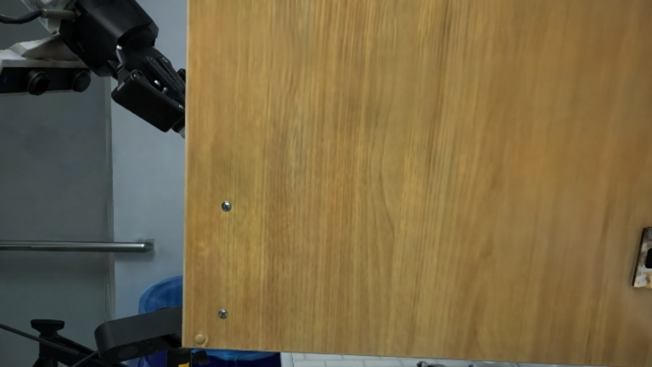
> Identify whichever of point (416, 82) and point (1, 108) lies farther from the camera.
point (1, 108)
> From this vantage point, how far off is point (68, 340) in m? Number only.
0.74
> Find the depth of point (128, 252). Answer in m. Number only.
2.15
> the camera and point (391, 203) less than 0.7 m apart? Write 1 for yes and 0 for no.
1
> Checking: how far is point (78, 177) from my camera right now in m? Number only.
2.18
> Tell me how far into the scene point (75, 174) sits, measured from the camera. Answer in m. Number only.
2.17
